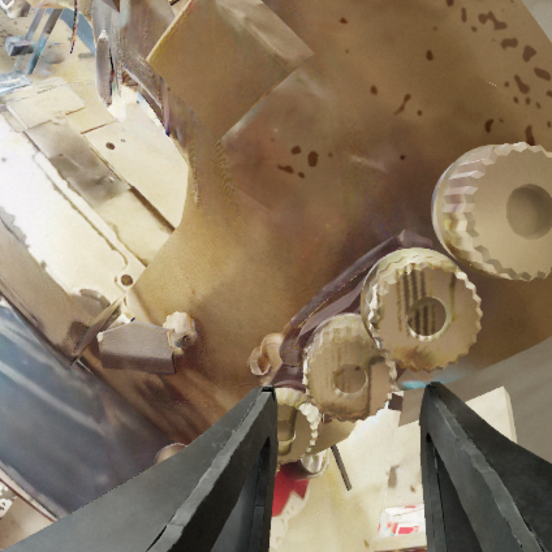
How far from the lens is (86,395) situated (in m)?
0.260

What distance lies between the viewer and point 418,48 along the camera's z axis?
0.303 ft

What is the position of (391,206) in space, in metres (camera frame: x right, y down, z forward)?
(0.038, -0.024, 0.118)

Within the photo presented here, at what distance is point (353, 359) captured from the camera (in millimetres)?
93

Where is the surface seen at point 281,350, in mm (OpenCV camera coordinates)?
(2, 31, 153)

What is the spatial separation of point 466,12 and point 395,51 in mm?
29

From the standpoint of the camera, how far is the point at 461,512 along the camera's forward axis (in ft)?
0.214

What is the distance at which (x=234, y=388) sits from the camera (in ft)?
0.723

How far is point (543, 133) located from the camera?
0.306 ft

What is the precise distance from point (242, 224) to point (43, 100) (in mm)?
225

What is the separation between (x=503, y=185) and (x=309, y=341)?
0.075 m

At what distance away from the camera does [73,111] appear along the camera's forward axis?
0.253 m

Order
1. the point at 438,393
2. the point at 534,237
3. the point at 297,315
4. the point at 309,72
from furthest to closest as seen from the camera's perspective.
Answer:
the point at 297,315, the point at 309,72, the point at 438,393, the point at 534,237

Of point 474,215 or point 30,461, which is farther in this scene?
point 30,461

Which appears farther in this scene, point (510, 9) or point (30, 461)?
point (30, 461)

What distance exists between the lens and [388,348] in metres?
0.076

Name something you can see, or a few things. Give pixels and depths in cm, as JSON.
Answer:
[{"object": "ribbed machine knob", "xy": [331, 362], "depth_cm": 9.4}]

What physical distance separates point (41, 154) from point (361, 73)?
0.223 m
